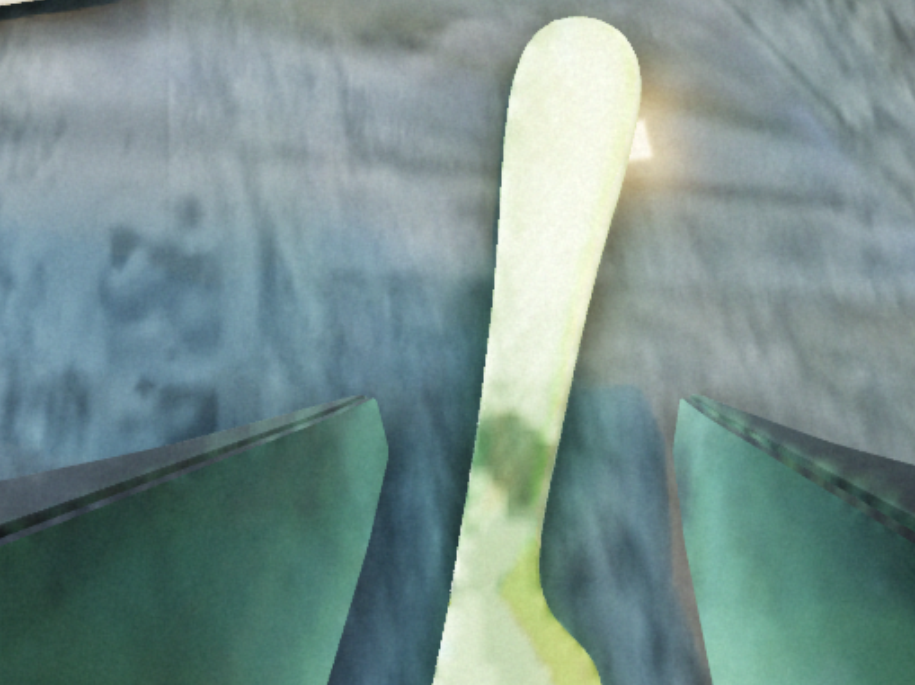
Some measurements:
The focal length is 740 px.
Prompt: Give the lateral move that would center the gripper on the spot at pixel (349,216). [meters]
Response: left: 0.031 m

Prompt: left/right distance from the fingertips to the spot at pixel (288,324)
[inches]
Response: left: 1.5 in

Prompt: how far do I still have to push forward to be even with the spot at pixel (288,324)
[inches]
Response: ~0.9 in

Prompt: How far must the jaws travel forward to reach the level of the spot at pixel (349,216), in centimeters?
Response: ~3.8 cm

